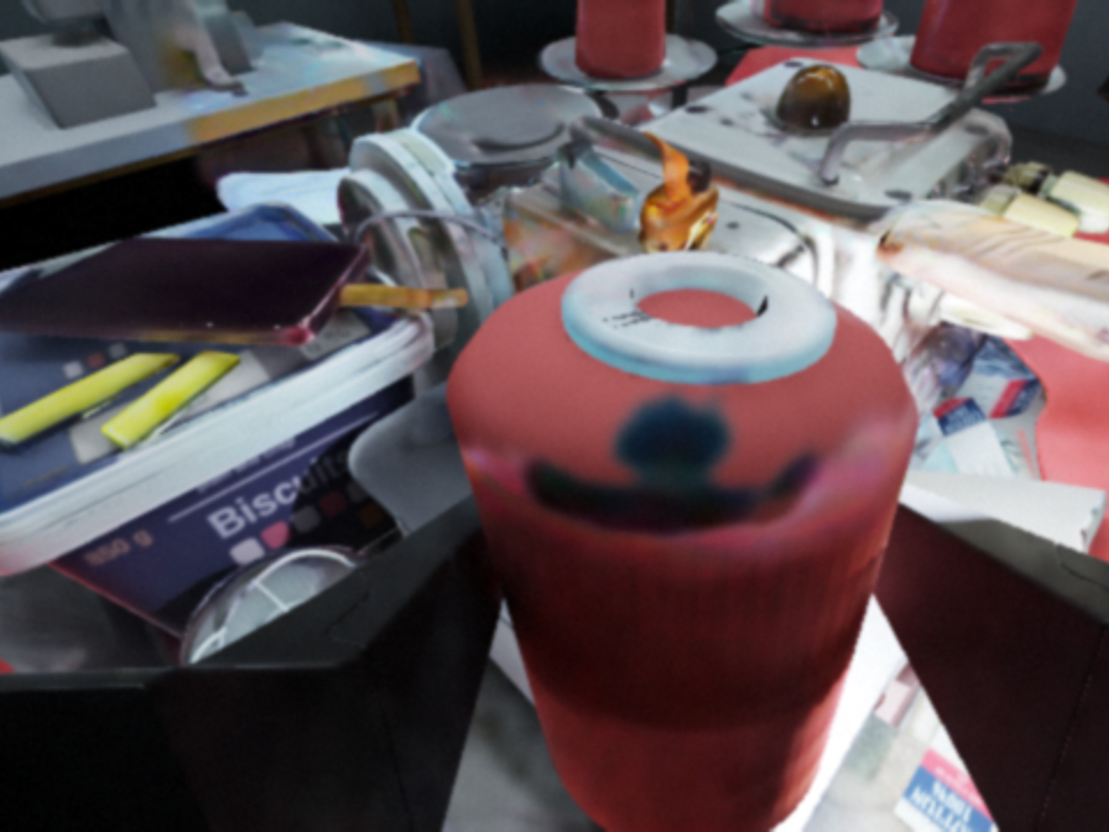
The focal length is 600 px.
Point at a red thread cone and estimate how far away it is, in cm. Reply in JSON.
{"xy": [756, 507], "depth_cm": 6.2}
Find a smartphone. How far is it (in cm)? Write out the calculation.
Location: (137, 287)
Endpoints: (20, 286), (339, 295)
Size in the image = √((339 − 20)² + (295 − 286)²) = 319 px
True size ≈ 14.9 cm
Distance from the camera = focal length × true size ÷ size in the image = 600 × 14.9 ÷ 319 = 28.0 cm
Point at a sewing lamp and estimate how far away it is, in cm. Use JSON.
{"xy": [1105, 324], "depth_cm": 9.4}
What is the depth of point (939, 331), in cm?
29.8
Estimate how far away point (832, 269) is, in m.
0.192
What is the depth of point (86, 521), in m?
0.218
